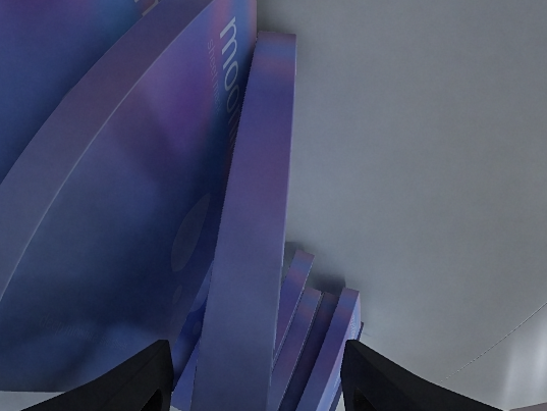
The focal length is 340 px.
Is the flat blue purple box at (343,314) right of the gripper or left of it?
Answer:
To grasp the flat blue purple box at (343,314), the jaws have to slide right.
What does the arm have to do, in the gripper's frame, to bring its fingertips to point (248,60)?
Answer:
The hand-frame displacement from the fingertips to point (248,60) is 0.1 inches left, 3.6 inches up and 3.2 inches forward.
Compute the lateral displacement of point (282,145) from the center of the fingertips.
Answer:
Measured left/right from the fingertips, point (282,145) sits 0.3 inches right.
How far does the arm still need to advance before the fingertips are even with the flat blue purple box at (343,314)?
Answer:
The approach-axis offset between the TCP and the flat blue purple box at (343,314) is 8.2 inches.
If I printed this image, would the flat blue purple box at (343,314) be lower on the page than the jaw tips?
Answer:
No.
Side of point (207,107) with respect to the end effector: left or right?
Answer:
Aligning the TCP with point (207,107) requires a shift to the left.
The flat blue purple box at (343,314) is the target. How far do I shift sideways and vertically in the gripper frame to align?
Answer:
In the gripper's own frame, pointing the fingers straight at the flat blue purple box at (343,314) calls for a shift of 3.6 inches right and 5.1 inches down.
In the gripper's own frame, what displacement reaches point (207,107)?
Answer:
Using the gripper's own axes, the move from the fingertips to point (207,107) is 0.7 inches left, 2.7 inches up and 2.0 inches forward.
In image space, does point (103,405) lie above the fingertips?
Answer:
No.
